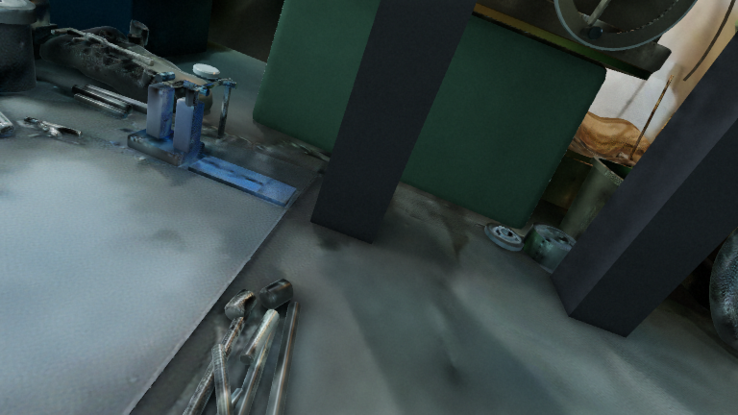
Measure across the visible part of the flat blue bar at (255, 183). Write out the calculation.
Physical size ≈ 22.1 cm
Opposite edges: (196, 162), (291, 197)
Apparent size = √((291 - 196)² + (197 - 162)²) = 101 px
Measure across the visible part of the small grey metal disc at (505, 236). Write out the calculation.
Physical size ≈ 11.0 cm
Opposite edges: (486, 225), (522, 247)
Apparent size = √((522 - 486)² + (247 - 225)²) = 42 px
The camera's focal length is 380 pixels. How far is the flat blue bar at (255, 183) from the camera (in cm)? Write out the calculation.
Depth = focal length × physical size / apparent size = 380 × 22.1 / 101 = 83.1 cm
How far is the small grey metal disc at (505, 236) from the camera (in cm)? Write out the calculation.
Depth = focal length × physical size / apparent size = 380 × 11.0 / 42 = 99.5 cm
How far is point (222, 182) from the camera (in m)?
0.81
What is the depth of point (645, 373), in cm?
75.8
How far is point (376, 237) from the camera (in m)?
0.84
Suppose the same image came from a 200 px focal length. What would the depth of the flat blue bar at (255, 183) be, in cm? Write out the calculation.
Depth = focal length × physical size / apparent size = 200 × 22.1 / 101 = 43.8 cm
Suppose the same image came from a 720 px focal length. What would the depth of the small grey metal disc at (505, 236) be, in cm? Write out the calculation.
Depth = focal length × physical size / apparent size = 720 × 11.0 / 42 = 188.6 cm
